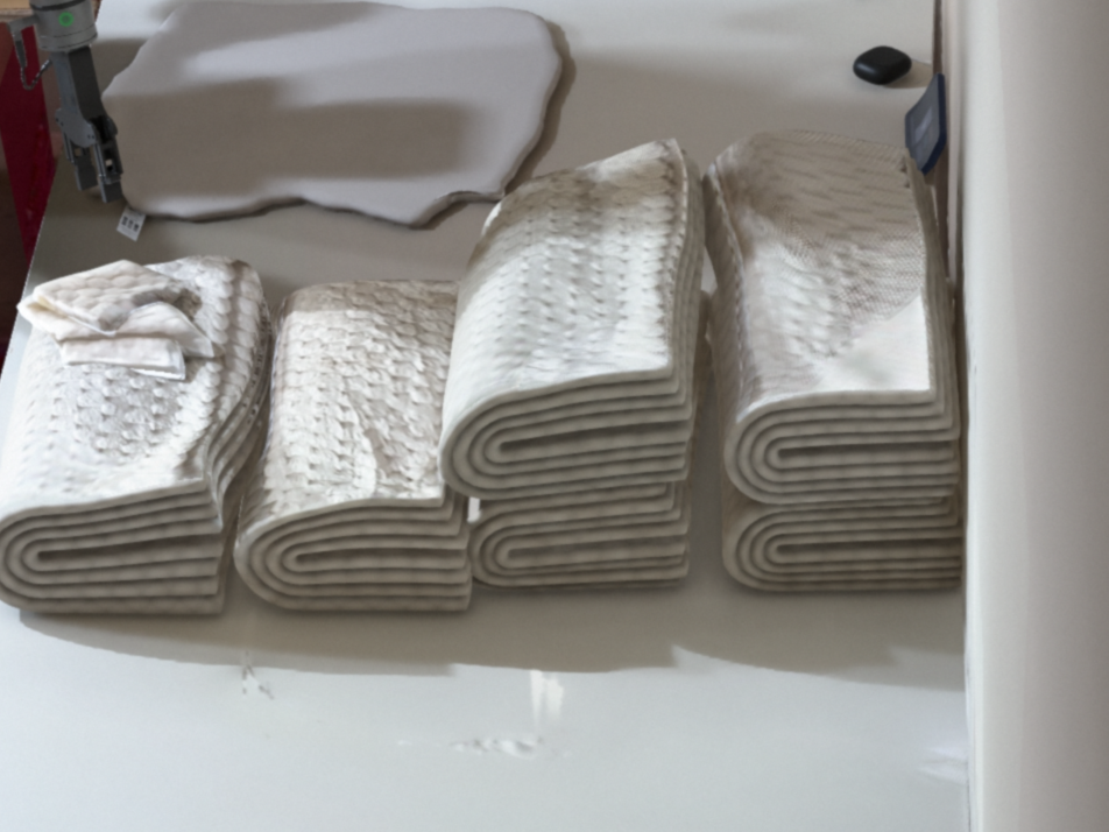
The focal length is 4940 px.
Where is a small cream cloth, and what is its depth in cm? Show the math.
Position in the image: (107, 323)
Endpoints: (17, 305), (192, 324)
Apparent span = sqrt((192 - 17)^2 + (324 - 305)^2) = 176 px
Real span ≈ 17.2 cm
Depth = focal length * real span / apparent span = 4940 * 17.2 / 176 = 482.8 cm
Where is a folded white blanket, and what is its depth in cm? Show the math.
Position in the image: (816, 344)
Endpoints: (720, 324), (949, 304)
Apparent span = sqrt((949 - 720)^2 + (324 - 304)^2) = 230 px
Real span ≈ 20.8 cm
Depth = focal length * real span / apparent span = 4940 * 20.8 / 230 = 446.7 cm
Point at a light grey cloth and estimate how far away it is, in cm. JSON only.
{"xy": [330, 115], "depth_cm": 517.0}
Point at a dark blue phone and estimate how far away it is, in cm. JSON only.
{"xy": [925, 113], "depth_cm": 508.8}
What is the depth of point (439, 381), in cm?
451.8
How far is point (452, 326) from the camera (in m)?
4.608
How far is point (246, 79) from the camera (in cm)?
524.4
